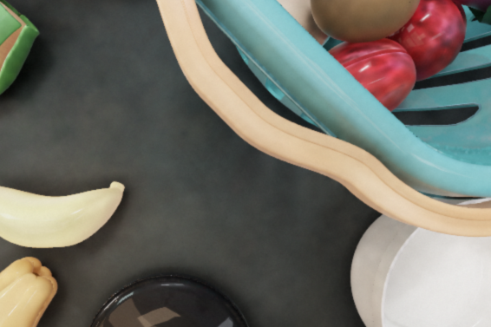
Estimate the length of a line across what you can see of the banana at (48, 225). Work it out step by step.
Real size: about 3.1 cm
Endpoints: (48, 196), (49, 247)
Size in pixels = sqrt((49 - 48)^2 + (247 - 196)^2) = 51 px
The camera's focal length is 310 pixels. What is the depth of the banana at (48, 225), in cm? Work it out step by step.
Depth = focal length * real size / size in pixels = 310 * 3.1 / 51 = 18.8 cm
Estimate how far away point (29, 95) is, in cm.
21.5
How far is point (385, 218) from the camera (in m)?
0.197
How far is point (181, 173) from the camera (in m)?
0.216
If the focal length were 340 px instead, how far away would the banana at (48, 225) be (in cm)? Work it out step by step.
Depth = focal length * real size / size in pixels = 340 * 3.1 / 51 = 20.7 cm
